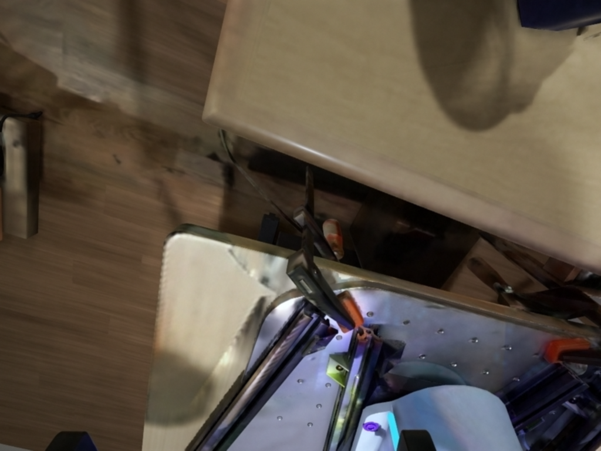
[request] Which has the lower depth value, the point at (x=242, y=71) or the point at (x=198, y=211)?
[reply] The point at (x=242, y=71)
[request] What is the distance between the point at (x=442, y=448) and the point at (x=438, y=231), measured point to point, in cm?
[reply] 54.2 centimeters
[request] Depth to the point at (x=468, y=93), please. Measure in cm.
[reply] 20.5 centimeters
[request] I'd like to know which is nearer the camera: the point at (x=27, y=245) or the point at (x=438, y=231).
[reply] The point at (x=438, y=231)
[request] Judging from the image, how far is the point at (x=27, y=245) from the point at (x=468, y=93), in cm?
[reply] 154.0 centimeters
[request] So which is further, the point at (x=442, y=448) or the point at (x=397, y=365)?
[reply] The point at (x=397, y=365)
